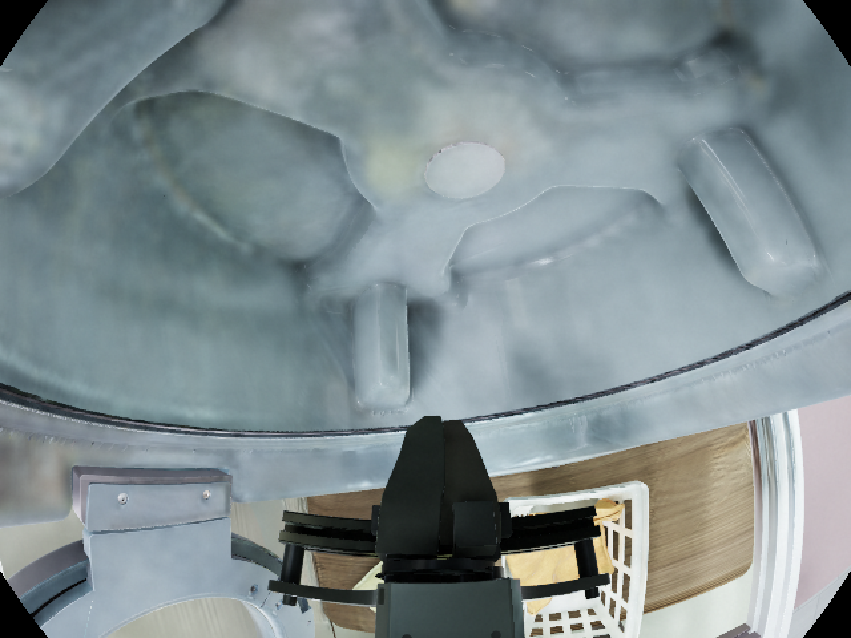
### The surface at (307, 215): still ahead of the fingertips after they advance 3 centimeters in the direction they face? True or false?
True.

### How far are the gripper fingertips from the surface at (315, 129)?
4.3 inches.

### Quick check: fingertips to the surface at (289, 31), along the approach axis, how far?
0.4 inches.

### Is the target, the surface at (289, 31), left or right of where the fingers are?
Left.

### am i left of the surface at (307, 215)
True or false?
False.

